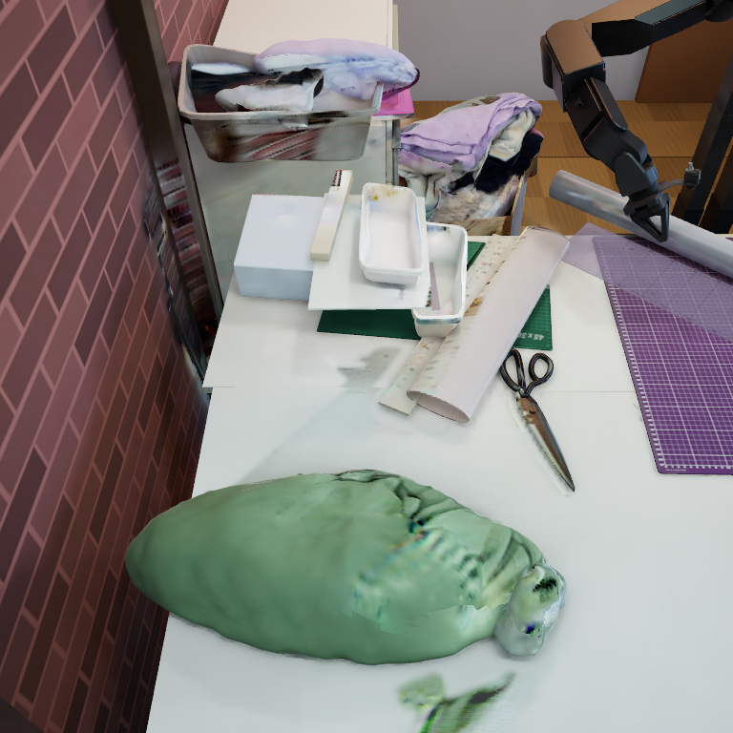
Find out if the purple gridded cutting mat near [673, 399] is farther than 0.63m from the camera Yep
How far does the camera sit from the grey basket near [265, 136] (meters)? 1.67
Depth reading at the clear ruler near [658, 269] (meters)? 1.49
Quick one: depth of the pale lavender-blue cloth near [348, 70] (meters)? 1.71
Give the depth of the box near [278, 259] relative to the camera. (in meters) 1.41
